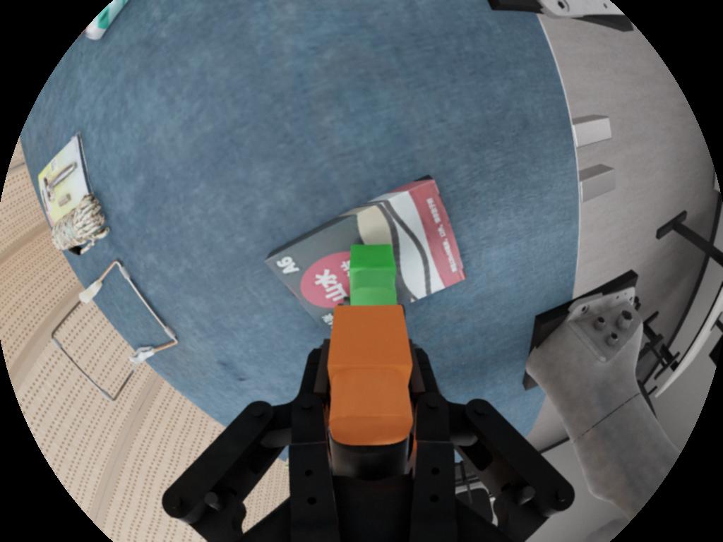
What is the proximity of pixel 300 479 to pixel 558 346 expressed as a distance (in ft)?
1.079

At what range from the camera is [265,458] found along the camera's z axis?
3.02 inches

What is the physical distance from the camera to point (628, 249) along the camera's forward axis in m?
1.002

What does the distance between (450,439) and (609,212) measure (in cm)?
161.2

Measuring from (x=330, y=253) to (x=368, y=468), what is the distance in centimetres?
18.9

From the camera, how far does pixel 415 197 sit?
18.1 cm

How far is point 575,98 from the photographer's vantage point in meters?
0.636

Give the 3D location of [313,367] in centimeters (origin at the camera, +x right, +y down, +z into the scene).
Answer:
(-2.2, 4.4, 10.9)

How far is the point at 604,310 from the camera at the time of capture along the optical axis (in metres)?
0.234

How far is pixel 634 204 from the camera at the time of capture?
84.5cm

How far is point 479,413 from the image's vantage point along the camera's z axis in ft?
0.250

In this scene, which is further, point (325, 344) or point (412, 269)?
point (412, 269)

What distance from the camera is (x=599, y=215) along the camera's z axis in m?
0.911

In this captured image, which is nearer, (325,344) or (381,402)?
(381,402)

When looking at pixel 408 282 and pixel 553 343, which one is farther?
pixel 553 343

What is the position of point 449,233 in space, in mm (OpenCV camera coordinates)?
(71, -30, 196)

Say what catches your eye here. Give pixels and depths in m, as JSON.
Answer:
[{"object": "green block", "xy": [377, 274], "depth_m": 0.163}, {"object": "yellow razor blister pack", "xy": [85, 190], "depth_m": 0.167}, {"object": "orange block", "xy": [359, 384], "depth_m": 0.080}]

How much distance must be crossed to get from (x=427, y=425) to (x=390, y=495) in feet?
0.095
